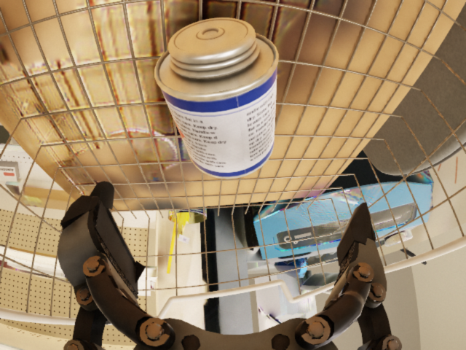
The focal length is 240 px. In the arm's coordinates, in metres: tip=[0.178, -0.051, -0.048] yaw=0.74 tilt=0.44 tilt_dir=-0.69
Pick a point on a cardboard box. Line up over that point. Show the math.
Cardboard box: pixel (145, 23)
Going straight down, the gripper lands at: (233, 159)
Error right in the image ~ -0.050 m
Error up in the image ~ 0.061 m
Image right, in the arm's axes = (cos(yaw), sin(yaw)) = (cos(0.74), sin(0.74)) = (0.738, 0.674)
Image up, in the arm's axes = (-sin(yaw), cos(yaw)) = (-0.674, 0.738)
Move = error right * image right + error up * image up = -0.050 * (0.738, 0.674) + 0.061 * (-0.674, 0.738) = (-0.078, 0.011) m
Goal = tip + move = (0.178, -0.051) + (-0.078, 0.011) = (0.100, -0.040) m
Length of the move = sqrt((-0.078)**2 + 0.011**2) = 0.079 m
Lined up before moving (within 0.02 m)? 0.079 >= 0.02, so no
